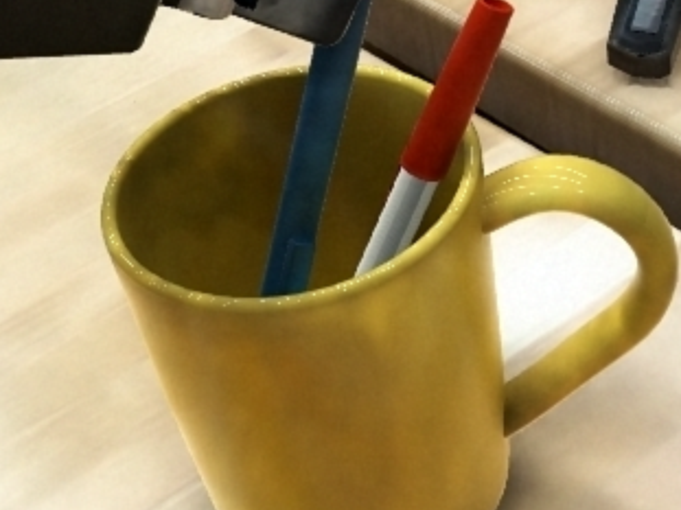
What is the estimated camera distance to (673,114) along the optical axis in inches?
18.99

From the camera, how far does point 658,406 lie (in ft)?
1.27

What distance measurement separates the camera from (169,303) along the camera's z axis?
29.8cm

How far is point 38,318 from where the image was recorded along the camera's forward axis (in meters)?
0.46

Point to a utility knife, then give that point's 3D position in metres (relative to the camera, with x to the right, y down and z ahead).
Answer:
[655, 18], at (0.110, -0.082, 0.507)

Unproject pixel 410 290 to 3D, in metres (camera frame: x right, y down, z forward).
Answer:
(0.014, 0.007, 0.296)

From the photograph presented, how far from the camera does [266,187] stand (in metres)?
0.37

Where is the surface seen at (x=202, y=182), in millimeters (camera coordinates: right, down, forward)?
(-34, -18, 359)

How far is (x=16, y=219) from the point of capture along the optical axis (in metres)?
0.50

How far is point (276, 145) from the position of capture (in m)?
0.36

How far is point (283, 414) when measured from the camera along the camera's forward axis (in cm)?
30.9

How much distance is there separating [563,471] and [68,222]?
0.667 ft

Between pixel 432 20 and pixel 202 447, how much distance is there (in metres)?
0.27
